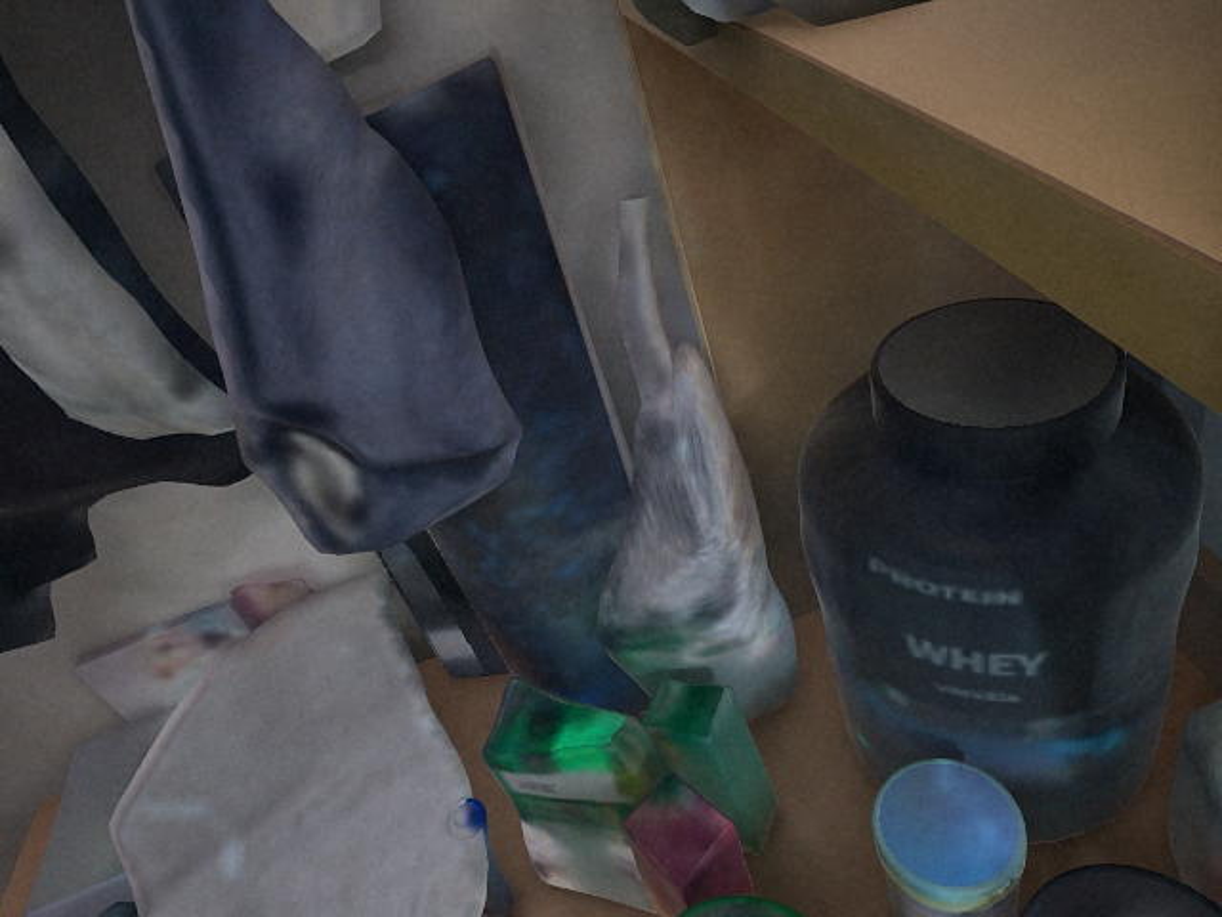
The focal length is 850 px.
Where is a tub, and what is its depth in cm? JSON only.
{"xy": [942, 835], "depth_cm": 40.6}
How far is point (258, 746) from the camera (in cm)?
59.7
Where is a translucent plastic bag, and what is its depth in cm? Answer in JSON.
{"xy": [674, 598], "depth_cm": 51.2}
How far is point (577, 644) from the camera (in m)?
0.59
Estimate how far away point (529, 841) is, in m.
0.55
